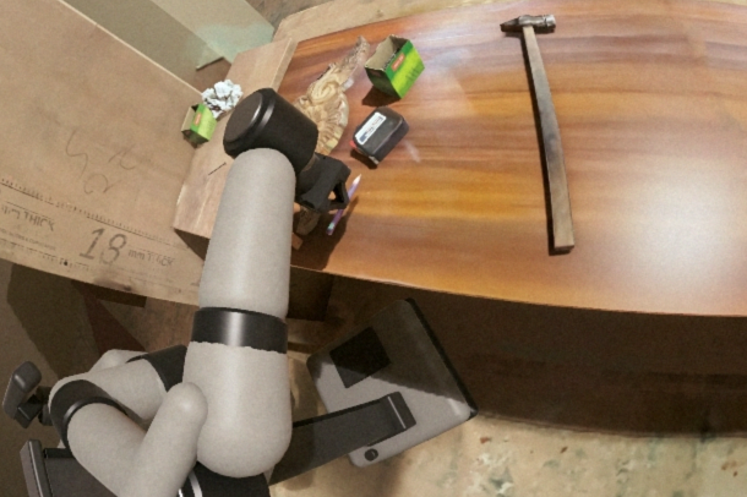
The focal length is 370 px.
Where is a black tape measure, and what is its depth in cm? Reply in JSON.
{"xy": [390, 130], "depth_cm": 55.6}
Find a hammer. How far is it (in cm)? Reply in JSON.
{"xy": [556, 178], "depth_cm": 41.7}
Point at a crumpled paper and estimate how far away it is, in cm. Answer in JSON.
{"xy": [223, 102], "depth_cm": 88.3}
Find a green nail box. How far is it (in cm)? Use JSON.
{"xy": [408, 61], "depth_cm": 57.7}
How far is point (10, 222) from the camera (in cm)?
50.4
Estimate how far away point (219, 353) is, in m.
0.181
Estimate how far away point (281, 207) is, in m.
0.244
